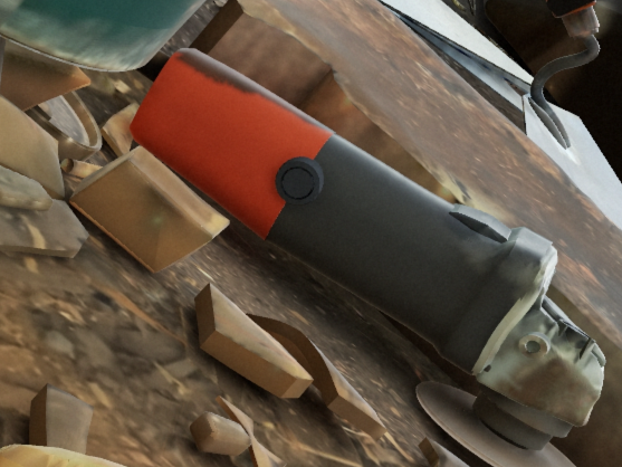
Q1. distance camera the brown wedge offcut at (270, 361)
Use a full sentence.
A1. The camera is 106.6 centimetres from the brown wedge offcut at (270, 361).

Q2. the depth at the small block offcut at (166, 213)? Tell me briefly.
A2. Roughly 109.3 centimetres.

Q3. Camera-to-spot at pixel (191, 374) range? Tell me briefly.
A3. That's 104.5 centimetres.

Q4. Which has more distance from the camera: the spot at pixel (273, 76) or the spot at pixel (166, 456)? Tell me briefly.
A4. The spot at pixel (273, 76) sits farther back.

